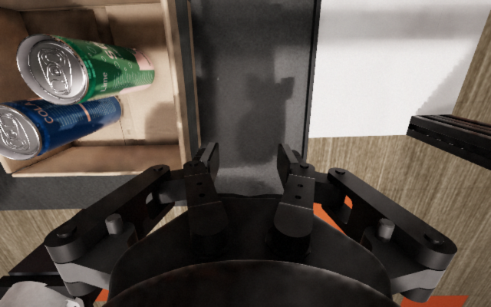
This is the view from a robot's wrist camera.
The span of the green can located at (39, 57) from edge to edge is 5.6 centimeters.
